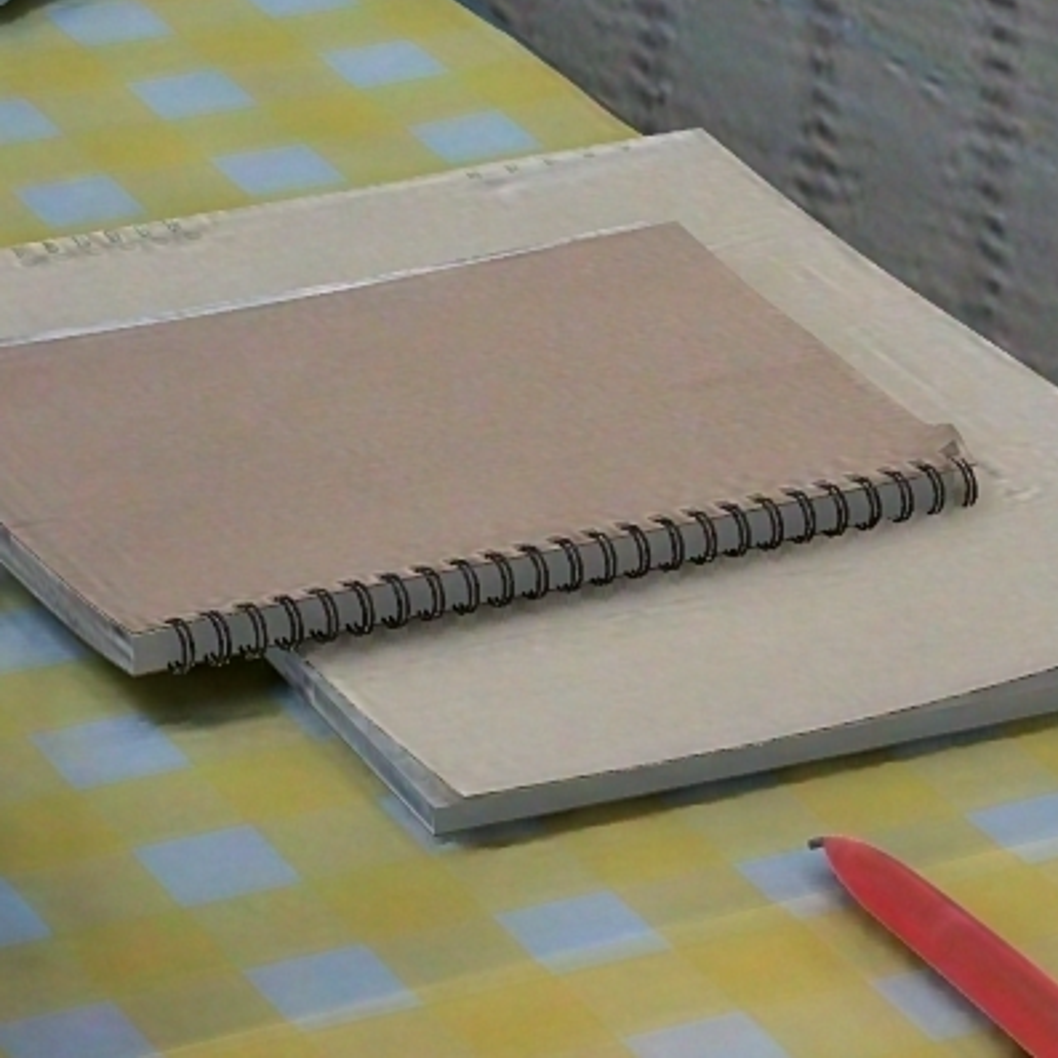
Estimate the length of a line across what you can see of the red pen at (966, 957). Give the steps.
True size ~ 1.3 cm
Endpoints: (948, 980), (991, 930)
Size in the image = sqrt((991 - 948)**2 + (980 - 930)**2) = 66 px
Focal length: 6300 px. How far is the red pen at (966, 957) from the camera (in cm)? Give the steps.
Depth = focal length * true size / size in the image = 6300 * 1.3 / 66 = 124.1 cm
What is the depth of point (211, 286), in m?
1.53
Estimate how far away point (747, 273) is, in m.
1.56
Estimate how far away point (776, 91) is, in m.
1.98
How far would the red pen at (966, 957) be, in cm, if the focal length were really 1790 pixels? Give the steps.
Depth = focal length * true size / size in the image = 1790 * 1.3 / 66 = 35.3 cm
